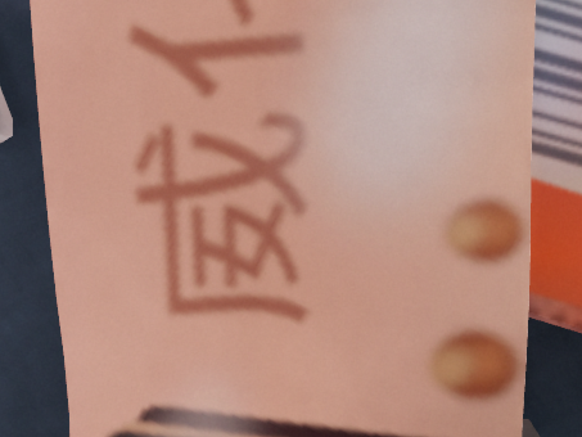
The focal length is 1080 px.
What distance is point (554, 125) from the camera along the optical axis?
176 mm

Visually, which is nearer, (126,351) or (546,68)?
(126,351)

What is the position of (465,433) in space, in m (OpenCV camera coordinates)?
(0.019, 0.023, 0.116)

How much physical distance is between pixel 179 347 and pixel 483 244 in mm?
34

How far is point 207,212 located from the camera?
111mm

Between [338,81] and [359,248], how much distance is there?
0.68 inches

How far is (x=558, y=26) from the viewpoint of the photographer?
173 millimetres

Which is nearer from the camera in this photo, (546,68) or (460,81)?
(460,81)

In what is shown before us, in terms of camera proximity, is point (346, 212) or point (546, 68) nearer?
point (346, 212)

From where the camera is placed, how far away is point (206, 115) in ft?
0.358

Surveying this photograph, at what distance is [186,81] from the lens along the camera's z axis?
0.356ft

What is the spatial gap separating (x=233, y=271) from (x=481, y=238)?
0.085 feet

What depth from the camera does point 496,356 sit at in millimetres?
114

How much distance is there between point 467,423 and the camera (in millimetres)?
115

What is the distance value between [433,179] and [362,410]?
2.6 centimetres

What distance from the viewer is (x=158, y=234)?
0.111 meters

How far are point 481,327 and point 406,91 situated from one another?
1.02 inches

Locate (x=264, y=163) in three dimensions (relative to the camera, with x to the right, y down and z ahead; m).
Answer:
(-0.003, -0.006, 0.110)

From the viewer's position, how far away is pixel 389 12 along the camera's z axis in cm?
10.8

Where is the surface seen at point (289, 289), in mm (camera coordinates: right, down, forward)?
(0, 7, 113)
